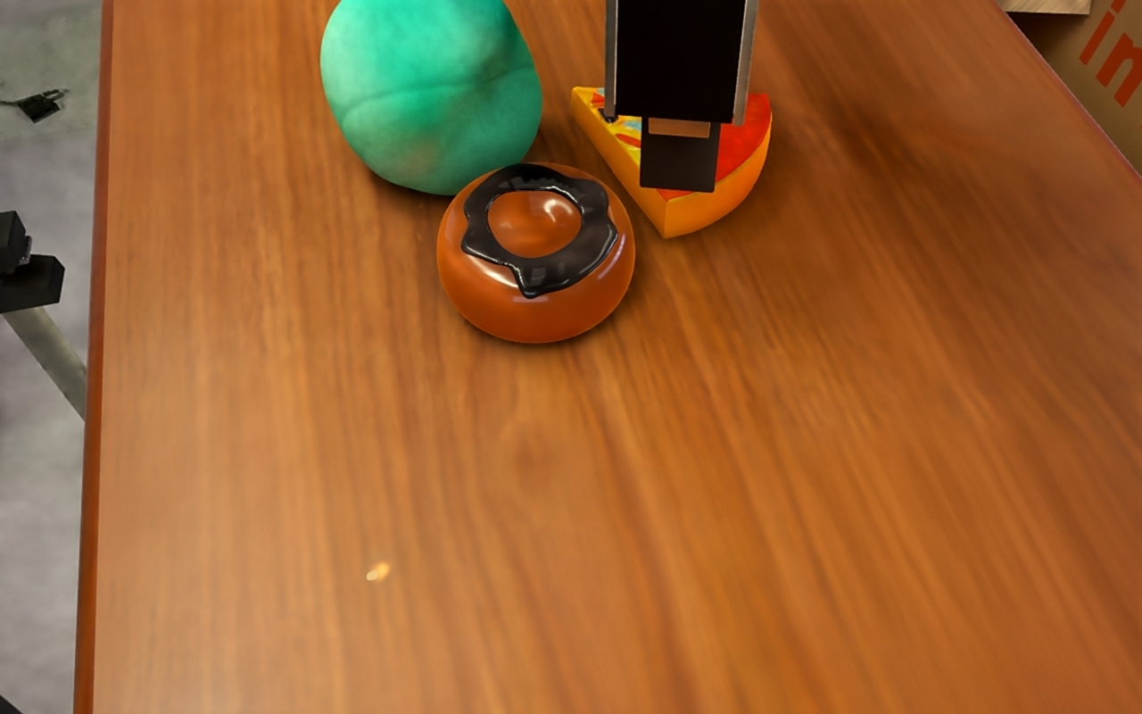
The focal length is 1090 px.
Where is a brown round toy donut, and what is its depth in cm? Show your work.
Pixel: (504, 244)
Edges: (437, 252), (635, 252)
Span in the image = 635 - 437 = 198 px
Actual span ≈ 5.9 cm
Distance = focal length * actual span / span in the image = 1090 * 5.9 / 198 = 32.5 cm
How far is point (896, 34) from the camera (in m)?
0.418
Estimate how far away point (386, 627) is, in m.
0.275
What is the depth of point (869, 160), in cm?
37.5
